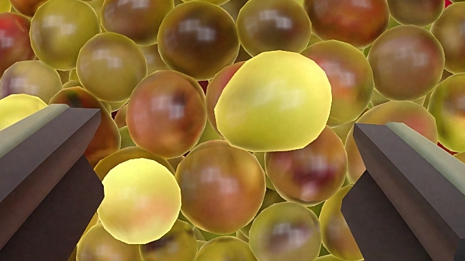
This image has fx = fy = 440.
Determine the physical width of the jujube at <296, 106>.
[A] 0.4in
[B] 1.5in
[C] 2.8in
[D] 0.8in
[B]
